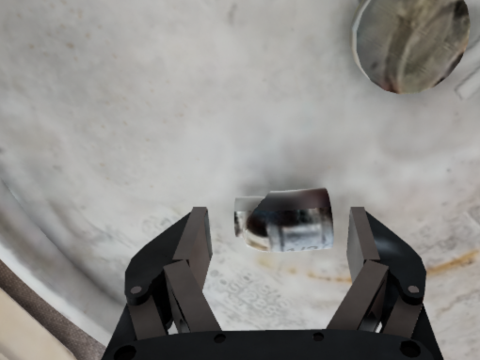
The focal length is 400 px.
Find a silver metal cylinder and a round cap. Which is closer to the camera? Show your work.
Silver metal cylinder: at (295, 218), depth ≈ 18.1 cm
Round cap: at (415, 55), depth ≈ 15.4 cm
Compare the depths: 15.4 < 18.1
Closer to the camera: round cap
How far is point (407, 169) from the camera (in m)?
0.200
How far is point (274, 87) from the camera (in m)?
0.180
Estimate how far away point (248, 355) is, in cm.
9.6
